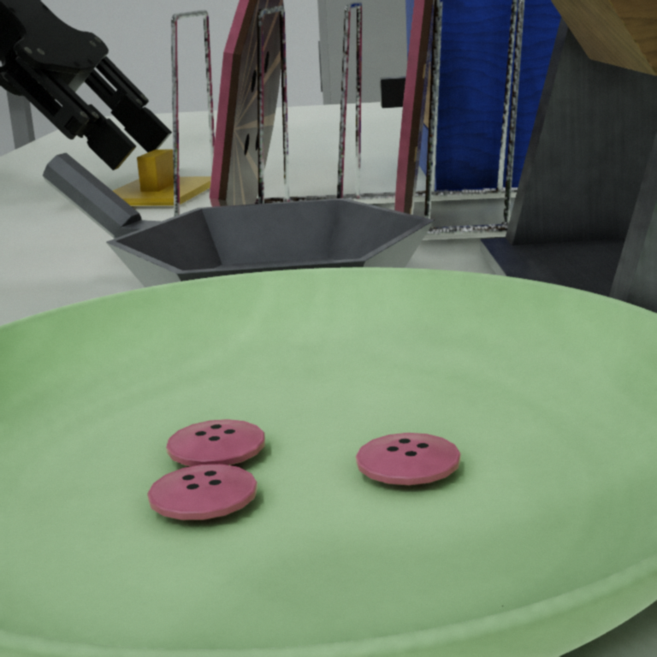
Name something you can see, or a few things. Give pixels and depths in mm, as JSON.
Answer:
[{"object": "button", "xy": [222, 494], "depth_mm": 220}, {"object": "silver wire plate shelf", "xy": [484, 230], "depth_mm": 447}, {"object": "striped brown disc", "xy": [415, 133], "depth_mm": 414}]

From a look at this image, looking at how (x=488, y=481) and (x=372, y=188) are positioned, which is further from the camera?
(x=372, y=188)

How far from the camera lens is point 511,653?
14.6cm

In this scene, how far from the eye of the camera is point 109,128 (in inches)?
21.77

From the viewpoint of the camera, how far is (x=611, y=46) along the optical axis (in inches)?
12.80

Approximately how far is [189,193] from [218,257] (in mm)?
160

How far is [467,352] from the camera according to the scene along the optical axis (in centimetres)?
29.5

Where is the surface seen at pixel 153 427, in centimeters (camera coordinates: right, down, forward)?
(-4.5, 2.5, 27.0)

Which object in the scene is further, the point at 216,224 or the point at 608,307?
the point at 216,224

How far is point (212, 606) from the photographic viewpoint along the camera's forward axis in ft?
0.624

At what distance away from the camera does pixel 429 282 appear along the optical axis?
30.8cm

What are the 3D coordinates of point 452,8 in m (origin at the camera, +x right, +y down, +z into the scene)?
(0.060, -0.155, 0.514)

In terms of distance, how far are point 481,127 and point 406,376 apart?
27.2 centimetres

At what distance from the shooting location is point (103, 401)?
0.283m

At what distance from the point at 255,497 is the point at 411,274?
105mm

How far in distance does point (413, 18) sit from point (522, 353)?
18.0 centimetres

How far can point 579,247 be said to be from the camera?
0.401 metres

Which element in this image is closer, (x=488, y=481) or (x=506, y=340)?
(x=488, y=481)
